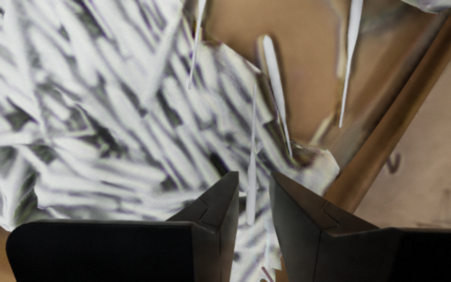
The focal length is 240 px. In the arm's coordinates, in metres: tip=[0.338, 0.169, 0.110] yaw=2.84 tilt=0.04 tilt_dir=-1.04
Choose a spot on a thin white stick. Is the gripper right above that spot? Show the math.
Thin white stick: pixel (252, 190)
Going straight down, the gripper lands at: (251, 156)
Error right in the image ≈ 0.001 m
Error up in the image ≈ -0.022 m
Image right, in the arm's axes = (cos(yaw), sin(yaw)) = (cos(2.84), sin(2.84)) = (-0.955, 0.297)
Image up, in the arm's axes = (-sin(yaw), cos(yaw)) = (-0.297, -0.955)
Move = error right × image right + error up × image up = 0.001 × (-0.955, 0.297) + (-0.022) × (-0.297, -0.955) = (0.006, 0.021) m
Target = tip + move = (0.338, 0.169) + (0.006, 0.021) = (0.344, 0.190) m
Length of the move = √(0.006² + 0.021²) = 0.022 m
Lined up (within 0.02 m)? 0.022 ≥ 0.02, so no
